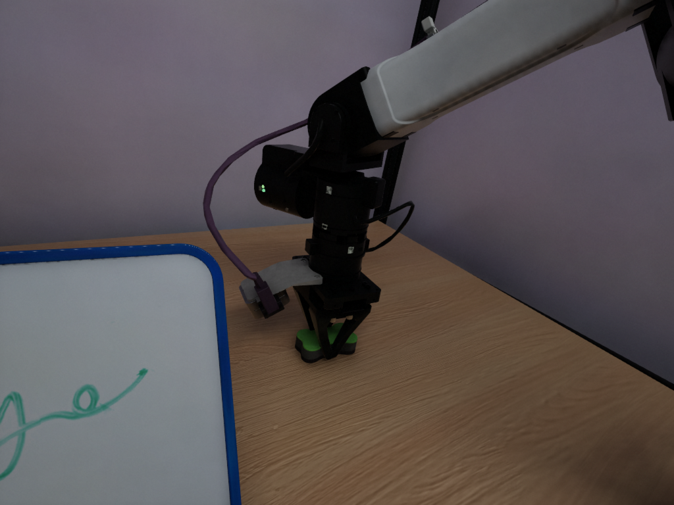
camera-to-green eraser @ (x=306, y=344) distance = 41 cm.
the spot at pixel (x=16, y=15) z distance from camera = 47 cm.
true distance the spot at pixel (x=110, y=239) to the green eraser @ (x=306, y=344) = 42 cm.
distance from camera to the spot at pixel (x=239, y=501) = 19 cm.
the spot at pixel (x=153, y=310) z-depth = 18 cm.
